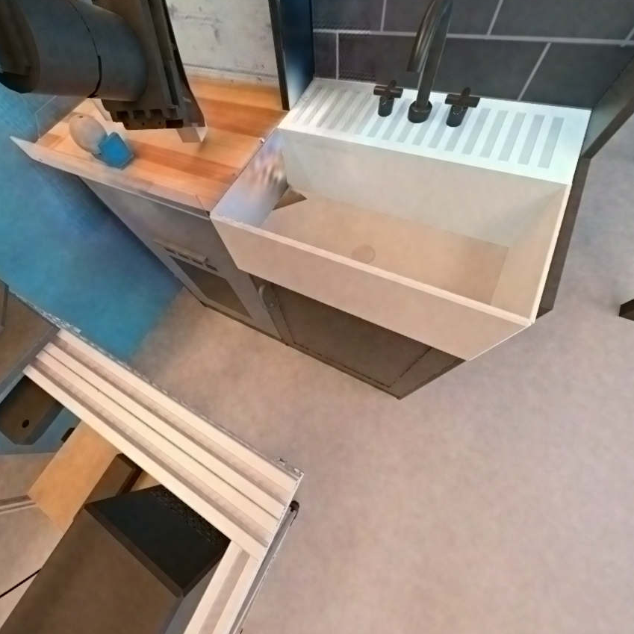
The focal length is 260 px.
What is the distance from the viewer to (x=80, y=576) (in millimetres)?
238

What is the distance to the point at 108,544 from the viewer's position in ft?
0.822

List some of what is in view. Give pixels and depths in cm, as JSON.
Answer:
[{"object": "blue arch block", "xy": [115, 145], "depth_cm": 34.1}, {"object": "wooden ball", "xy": [78, 128], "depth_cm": 31.4}]

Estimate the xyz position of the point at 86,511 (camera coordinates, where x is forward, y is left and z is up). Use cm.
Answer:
(26.4, 27.0, -22.8)

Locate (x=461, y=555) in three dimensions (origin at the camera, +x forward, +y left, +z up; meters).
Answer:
(0.574, -0.305, -0.521)

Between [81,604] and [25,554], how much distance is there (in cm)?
72.0

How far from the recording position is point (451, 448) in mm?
665

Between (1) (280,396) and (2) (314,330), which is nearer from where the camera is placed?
(2) (314,330)

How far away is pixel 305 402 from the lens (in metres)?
0.724

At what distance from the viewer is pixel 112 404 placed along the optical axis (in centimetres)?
15.4

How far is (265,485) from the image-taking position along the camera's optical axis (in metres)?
0.137

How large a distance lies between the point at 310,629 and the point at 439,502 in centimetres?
38.9

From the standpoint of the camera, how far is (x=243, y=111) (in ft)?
1.285

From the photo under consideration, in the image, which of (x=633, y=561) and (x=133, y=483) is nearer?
(x=133, y=483)

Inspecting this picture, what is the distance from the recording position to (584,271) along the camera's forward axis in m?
0.861

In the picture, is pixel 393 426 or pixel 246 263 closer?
pixel 246 263

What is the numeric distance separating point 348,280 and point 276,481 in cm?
20.8

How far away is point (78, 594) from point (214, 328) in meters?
0.665
